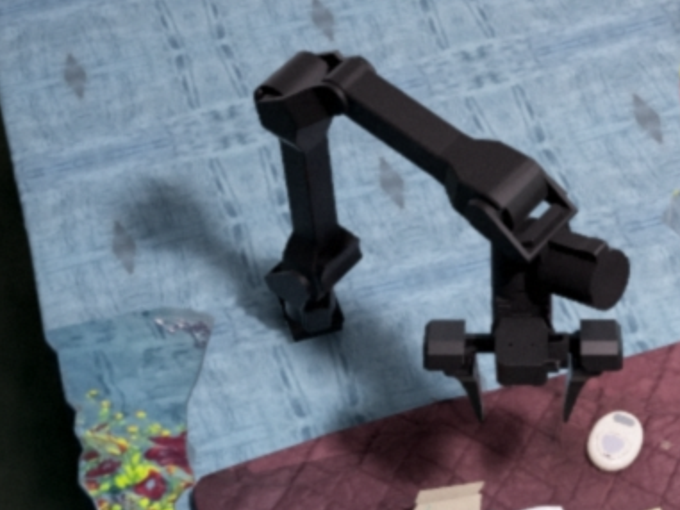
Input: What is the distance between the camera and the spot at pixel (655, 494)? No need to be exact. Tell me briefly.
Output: 1.8 m, roughly.
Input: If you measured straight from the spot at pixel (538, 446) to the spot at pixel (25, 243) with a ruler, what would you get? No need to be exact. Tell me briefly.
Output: Looks like 1.1 m.
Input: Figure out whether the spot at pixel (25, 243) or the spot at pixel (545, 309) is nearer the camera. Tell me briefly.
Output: The spot at pixel (545, 309) sits closer.
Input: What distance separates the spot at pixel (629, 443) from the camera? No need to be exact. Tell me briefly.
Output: Its depth is about 1.8 m.
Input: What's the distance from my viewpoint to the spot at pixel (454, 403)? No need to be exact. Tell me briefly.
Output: Roughly 1.8 m from the viewpoint.
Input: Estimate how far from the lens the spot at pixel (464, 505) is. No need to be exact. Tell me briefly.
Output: 1.7 m or so.
